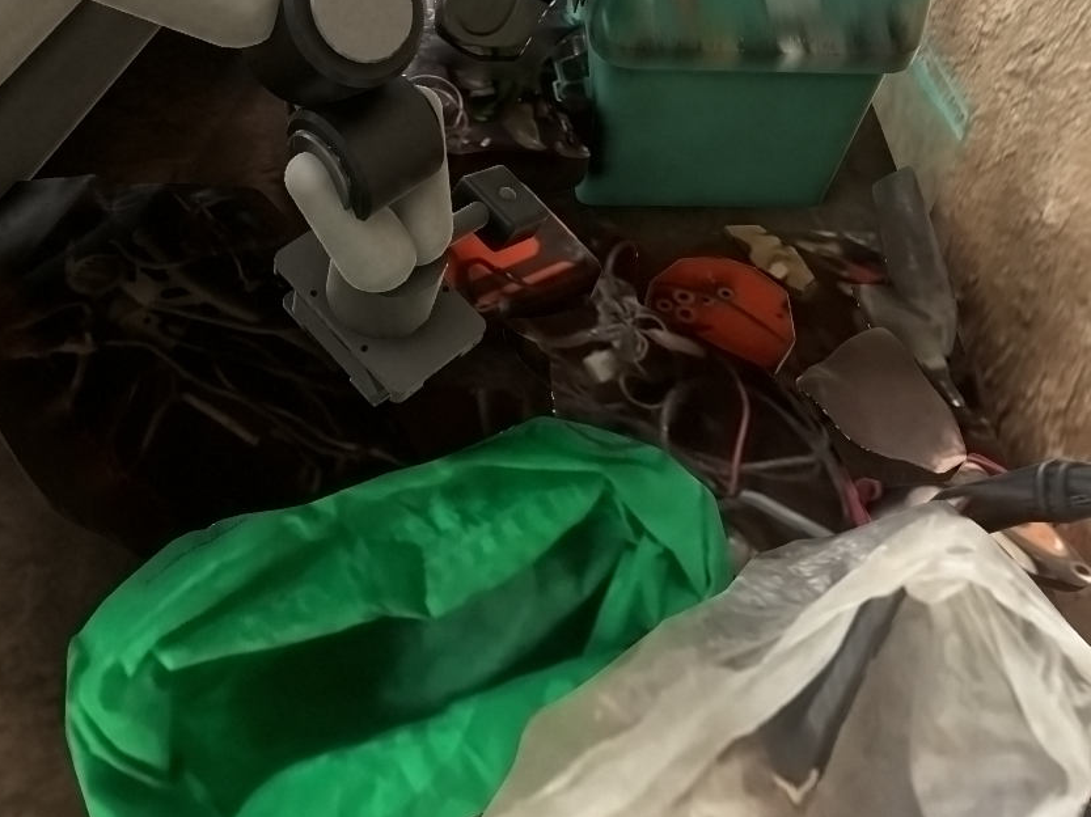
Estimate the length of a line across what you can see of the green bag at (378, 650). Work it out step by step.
Actual size: about 33.4 cm
Opposite edges: (86, 802), (701, 484)
Apparent size = sqrt((701 - 86)^2 + (802 - 484)^2) = 692 px
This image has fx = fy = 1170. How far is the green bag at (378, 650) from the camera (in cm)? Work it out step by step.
Distance = focal length * actual size / apparent size = 1170 * 33.4 / 692 = 56.5 cm
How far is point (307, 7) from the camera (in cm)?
46.1
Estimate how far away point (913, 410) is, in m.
0.698
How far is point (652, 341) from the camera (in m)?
0.715
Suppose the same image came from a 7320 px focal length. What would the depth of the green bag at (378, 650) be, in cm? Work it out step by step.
Distance = focal length * actual size / apparent size = 7320 * 33.4 / 692 = 353.3 cm
